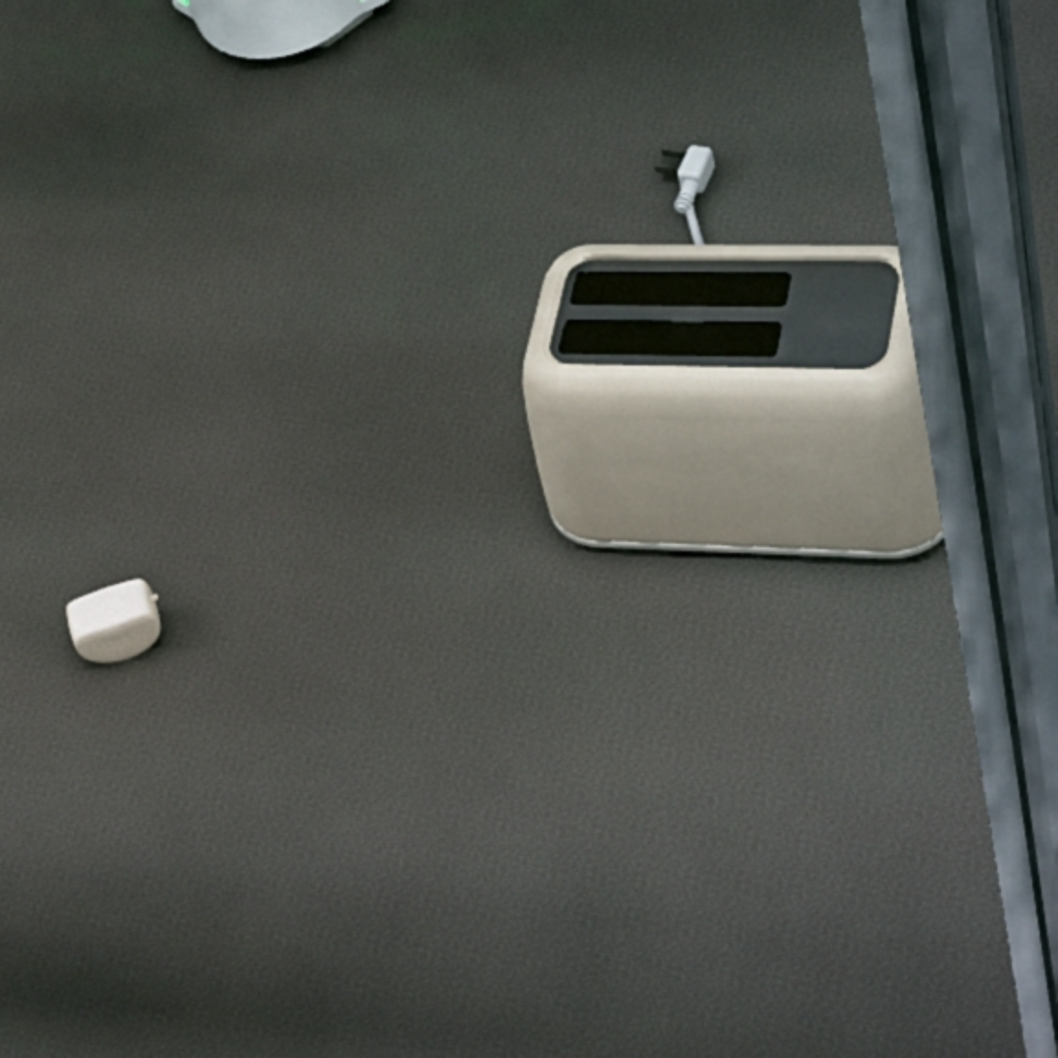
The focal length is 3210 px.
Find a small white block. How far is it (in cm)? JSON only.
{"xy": [120, 616], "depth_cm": 218.6}
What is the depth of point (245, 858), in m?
2.084
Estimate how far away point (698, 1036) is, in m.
1.911
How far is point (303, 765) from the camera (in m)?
2.116
